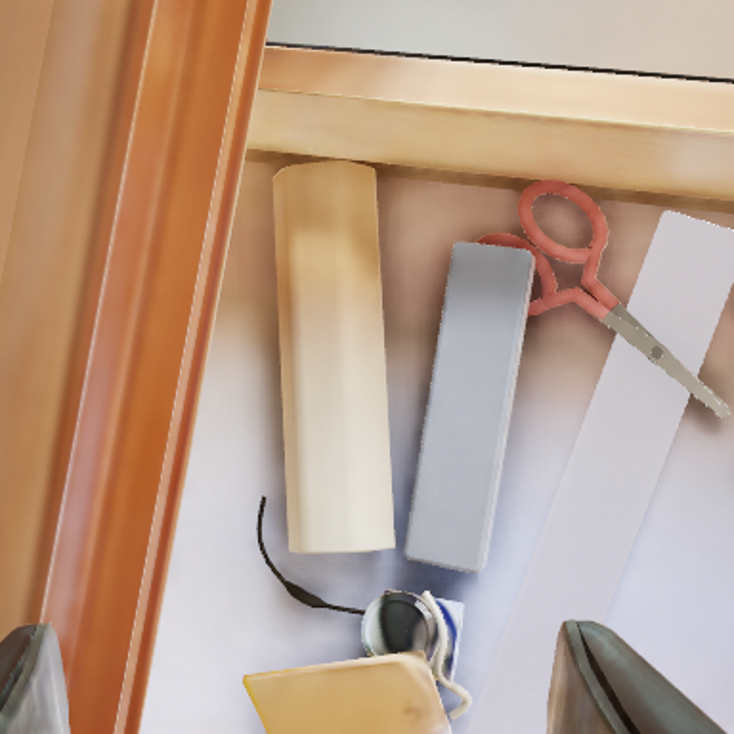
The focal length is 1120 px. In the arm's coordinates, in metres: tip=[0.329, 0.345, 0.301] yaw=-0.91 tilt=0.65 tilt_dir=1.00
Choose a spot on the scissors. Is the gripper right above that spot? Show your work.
Scissors: pixel (627, 323)
Spot straight below the gripper: (503, 514)
Gap right in the image ≈ 0.041 m
Gap up in the image ≈ 0.061 m
Image right, in the arm's axes = (cos(yaw), sin(yaw)) = (cos(-0.91), sin(-0.91)) = (0.614, -0.790)
Image up, in the arm's axes = (-sin(yaw), cos(yaw)) = (0.790, 0.614)
Move = gap right × image right + gap up × image up = 0.041 × (0.614, -0.790) + 0.061 × (0.790, 0.614) = (0.073, 0.005) m
New position = tip + move = (0.329, 0.345) + (0.073, 0.005) = (0.402, 0.350) m
Distance to move = √(0.073² + 0.005²) = 0.073 m
Lined up (within 0.02 m)? 0.073 ≥ 0.02, so no
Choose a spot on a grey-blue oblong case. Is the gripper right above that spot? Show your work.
Grey-blue oblong case: pixel (484, 318)
Spot straight below the gripper: (503, 514)
Gap right in the image ≈ -0.002 m
Gap up in the image ≈ 0.064 m
Image right, in the arm's axes = (cos(yaw), sin(yaw)) = (cos(-0.91), sin(-0.91)) = (0.614, -0.790)
Image up, in the arm's axes = (-sin(yaw), cos(yaw)) = (0.790, 0.614)
Move = gap right × image right + gap up × image up = -0.002 × (0.614, -0.790) + 0.064 × (0.790, 0.614) = (0.049, 0.041) m
New position = tip + move = (0.329, 0.345) + (0.049, 0.041) = (0.378, 0.386) m
Distance to move = √(0.049² + 0.041²) = 0.064 m
Lined up (within 0.02 m)? 0.064 ≥ 0.02, so no
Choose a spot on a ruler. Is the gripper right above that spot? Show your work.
Ruler: pixel (618, 474)
Spot straight below the gripper: (503, 514)
Gap right in the image ≈ 0.038 m
Gap up in the image ≈ 0.013 m
Image right, in the arm's axes = (cos(yaw), sin(yaw)) = (cos(-0.91), sin(-0.91)) = (0.614, -0.790)
Image up, in the arm's axes = (-sin(yaw), cos(yaw)) = (0.790, 0.614)
Move = gap right × image right + gap up × image up = 0.038 × (0.614, -0.790) + 0.013 × (0.790, 0.614) = (0.034, -0.022) m
New position = tip + move = (0.329, 0.345) + (0.034, -0.022) = (0.363, 0.323) m
Distance to move = √(0.034² + (-0.022)²) = 0.040 m
Lined up (within 0.02 m)? 0.040 ≥ 0.02, so no
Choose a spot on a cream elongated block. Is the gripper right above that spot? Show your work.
Cream elongated block: pixel (325, 297)
Spot straight below the gripper: (503, 514)
Gap right in the image ≈ -0.052 m
Gap up in the image ≈ 0.072 m
Image right, in the arm's axes = (cos(yaw), sin(yaw)) = (cos(-0.91), sin(-0.91)) = (0.614, -0.790)
Image up, in the arm's axes = (-sin(yaw), cos(yaw)) = (0.790, 0.614)
Move = gap right × image right + gap up × image up = -0.052 × (0.614, -0.790) + 0.072 × (0.790, 0.614) = (0.025, 0.085) m
New position = tip + move = (0.329, 0.345) + (0.025, 0.085) = (0.354, 0.430) m
Distance to move = √(0.025² + 0.085²) = 0.089 m
Lined up (within 0.02 m)? 0.089 ≥ 0.02, so no
